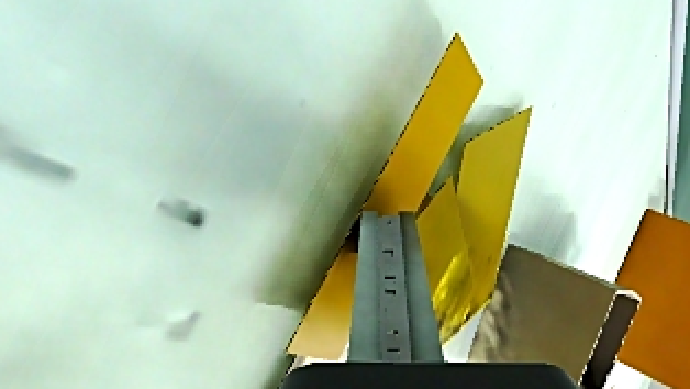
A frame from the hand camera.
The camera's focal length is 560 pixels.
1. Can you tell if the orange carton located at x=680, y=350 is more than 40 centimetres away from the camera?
yes
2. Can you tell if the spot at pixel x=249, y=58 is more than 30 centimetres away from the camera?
no
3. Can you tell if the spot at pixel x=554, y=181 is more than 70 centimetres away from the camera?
no
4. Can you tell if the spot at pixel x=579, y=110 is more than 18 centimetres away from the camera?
yes
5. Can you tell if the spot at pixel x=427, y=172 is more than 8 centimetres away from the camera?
yes
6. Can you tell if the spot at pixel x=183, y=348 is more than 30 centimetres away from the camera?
no
